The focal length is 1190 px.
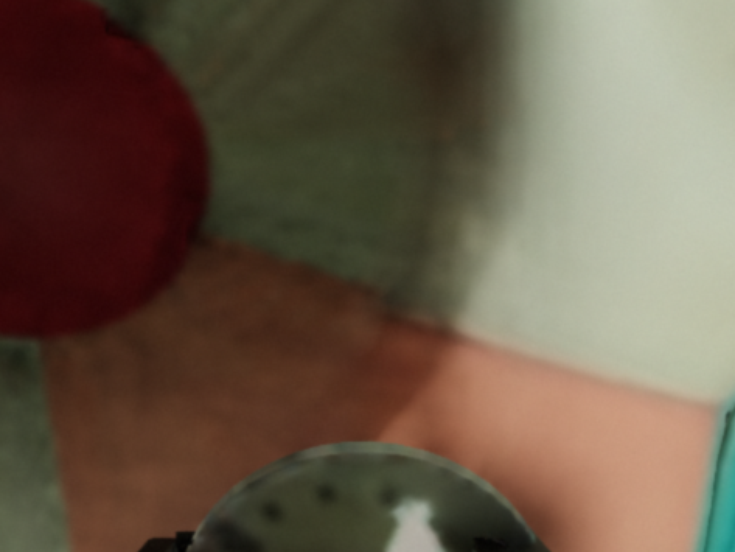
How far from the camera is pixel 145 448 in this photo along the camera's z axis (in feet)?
0.438

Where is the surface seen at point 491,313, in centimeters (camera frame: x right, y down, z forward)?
(1.4, 0.4, 13.4)

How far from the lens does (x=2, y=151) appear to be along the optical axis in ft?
0.392

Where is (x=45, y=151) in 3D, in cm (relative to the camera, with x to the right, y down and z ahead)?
(-3.3, -1.3, 12.0)

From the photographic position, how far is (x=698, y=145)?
128 mm

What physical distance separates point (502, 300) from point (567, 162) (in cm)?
1.7

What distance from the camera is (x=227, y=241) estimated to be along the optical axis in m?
0.128

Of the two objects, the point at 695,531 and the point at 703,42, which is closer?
the point at 703,42

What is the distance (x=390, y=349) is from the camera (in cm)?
13.3

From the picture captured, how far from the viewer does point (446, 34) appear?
0.121 metres

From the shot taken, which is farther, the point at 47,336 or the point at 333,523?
the point at 47,336

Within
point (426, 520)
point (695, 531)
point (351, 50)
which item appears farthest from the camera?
point (695, 531)

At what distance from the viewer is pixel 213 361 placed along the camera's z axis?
130mm

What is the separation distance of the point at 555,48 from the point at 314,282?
3.6 cm

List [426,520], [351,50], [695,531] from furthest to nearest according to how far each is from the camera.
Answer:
[695,531] → [351,50] → [426,520]

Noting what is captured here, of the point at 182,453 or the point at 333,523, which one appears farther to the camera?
the point at 182,453

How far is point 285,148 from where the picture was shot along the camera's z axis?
0.403ft

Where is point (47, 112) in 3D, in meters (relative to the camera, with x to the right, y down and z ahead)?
(-0.032, -0.016, 0.119)

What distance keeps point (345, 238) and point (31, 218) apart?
33 mm

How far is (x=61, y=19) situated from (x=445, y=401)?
0.059 metres

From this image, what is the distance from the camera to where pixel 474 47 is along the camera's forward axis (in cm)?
12.2

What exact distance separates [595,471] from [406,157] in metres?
0.045
